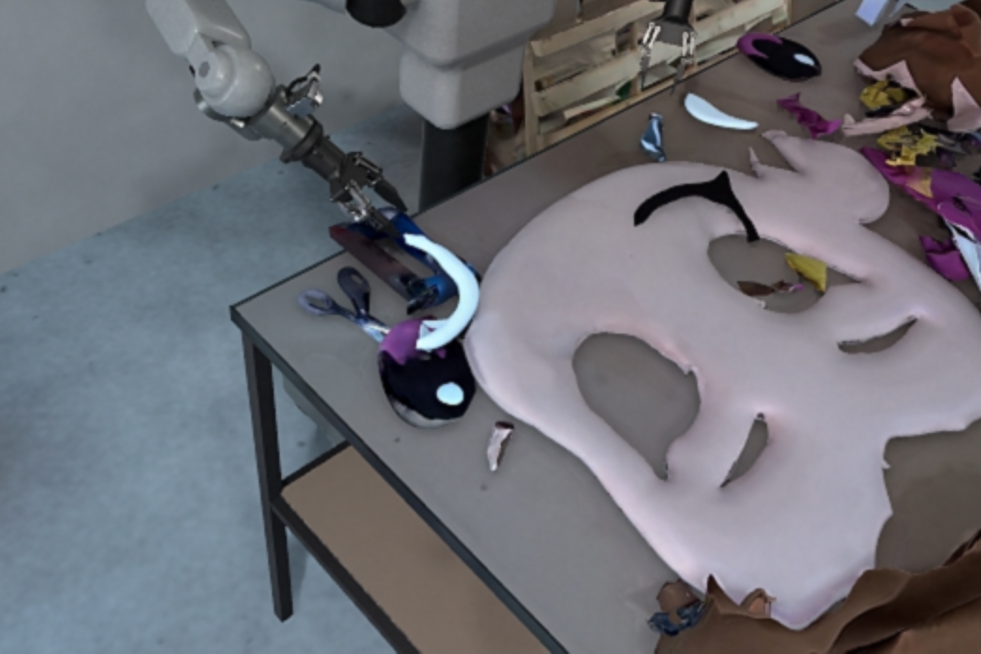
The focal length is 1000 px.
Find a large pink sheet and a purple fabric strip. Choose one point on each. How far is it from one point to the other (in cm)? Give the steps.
Large pink sheet: pixel (531, 285), depth ≈ 159.6 cm
Purple fabric strip: pixel (799, 109), depth ≈ 199.6 cm
Gap in the image plane ≈ 64.3 cm
Depth gap = 199.6 - 159.6 = 40.0 cm
Straight-line distance = √(gap in the image plane² + depth gap²) = √(64.3² + 40.0²) = 75.7 cm
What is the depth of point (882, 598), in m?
1.25
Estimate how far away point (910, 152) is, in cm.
186.0
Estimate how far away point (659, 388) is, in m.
1.52
